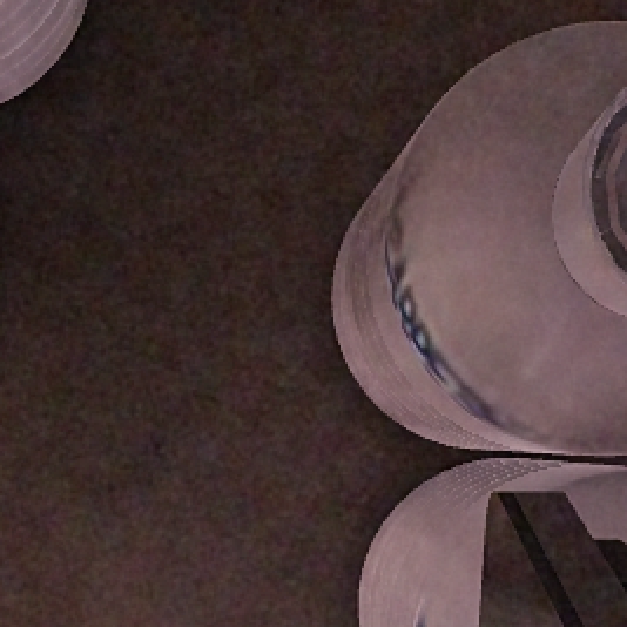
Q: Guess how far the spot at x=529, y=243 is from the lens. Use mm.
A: 292 millimeters
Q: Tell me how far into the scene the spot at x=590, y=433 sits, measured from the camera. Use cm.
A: 31.1 centimeters
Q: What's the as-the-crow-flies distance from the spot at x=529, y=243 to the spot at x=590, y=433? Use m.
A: 0.043 meters
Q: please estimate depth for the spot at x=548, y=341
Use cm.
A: 29.8 centimeters
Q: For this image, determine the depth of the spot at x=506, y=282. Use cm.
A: 29.7 centimeters
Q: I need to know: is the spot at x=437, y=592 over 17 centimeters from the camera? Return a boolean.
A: true
